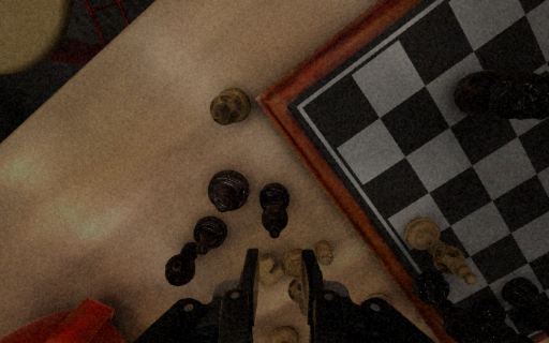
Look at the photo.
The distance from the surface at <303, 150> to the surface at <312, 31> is 92 mm.
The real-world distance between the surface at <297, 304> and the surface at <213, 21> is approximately 276 mm.
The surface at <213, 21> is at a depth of 218 mm.
